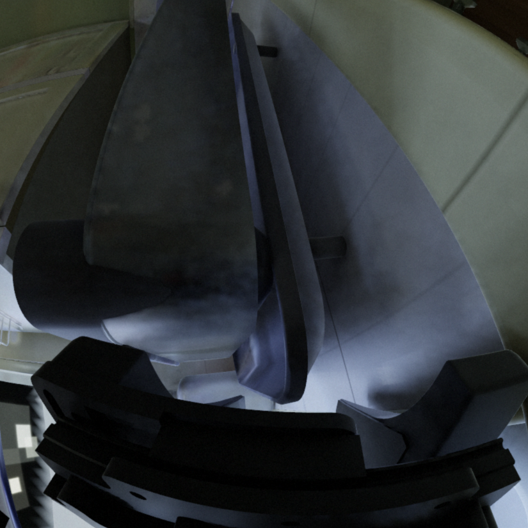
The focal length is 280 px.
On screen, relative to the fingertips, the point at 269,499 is lower.
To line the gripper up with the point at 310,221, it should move 0.011 m right and 0.082 m up.
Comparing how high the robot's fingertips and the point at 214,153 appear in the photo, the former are lower.
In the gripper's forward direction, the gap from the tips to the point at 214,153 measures 0.015 m.
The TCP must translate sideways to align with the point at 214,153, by 0.035 m left.
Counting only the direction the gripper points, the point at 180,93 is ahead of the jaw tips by 0.039 m.
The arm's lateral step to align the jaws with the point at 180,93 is 0.062 m left.
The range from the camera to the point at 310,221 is 0.202 m.
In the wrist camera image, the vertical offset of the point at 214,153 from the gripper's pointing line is 0.131 m up.
